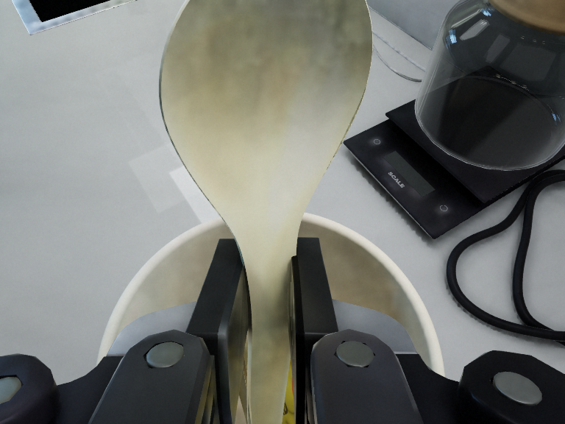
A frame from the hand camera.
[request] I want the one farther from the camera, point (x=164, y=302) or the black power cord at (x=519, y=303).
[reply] black power cord at (x=519, y=303)
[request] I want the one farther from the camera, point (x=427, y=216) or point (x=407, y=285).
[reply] point (x=427, y=216)
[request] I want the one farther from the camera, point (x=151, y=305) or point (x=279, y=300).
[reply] point (x=151, y=305)
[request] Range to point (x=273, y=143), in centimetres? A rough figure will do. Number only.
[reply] 8
